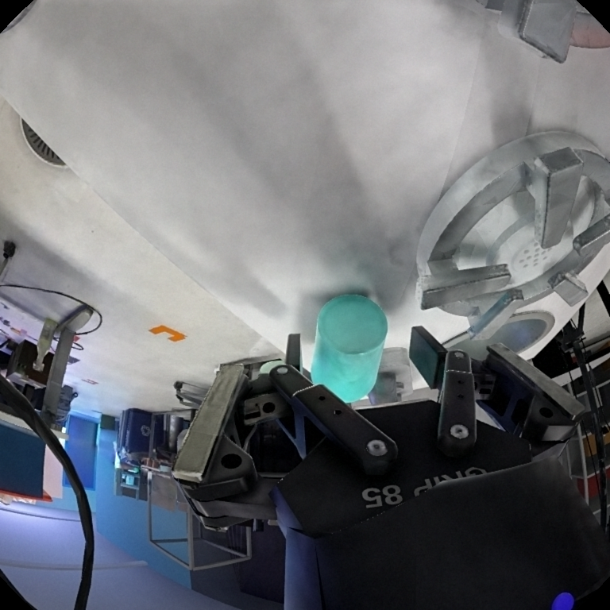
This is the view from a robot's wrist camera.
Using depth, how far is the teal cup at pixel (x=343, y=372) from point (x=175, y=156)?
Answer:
13.1 cm.
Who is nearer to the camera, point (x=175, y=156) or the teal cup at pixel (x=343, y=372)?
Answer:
Point (x=175, y=156).
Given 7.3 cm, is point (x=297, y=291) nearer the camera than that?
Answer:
No.
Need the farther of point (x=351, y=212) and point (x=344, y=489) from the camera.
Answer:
Point (x=351, y=212).
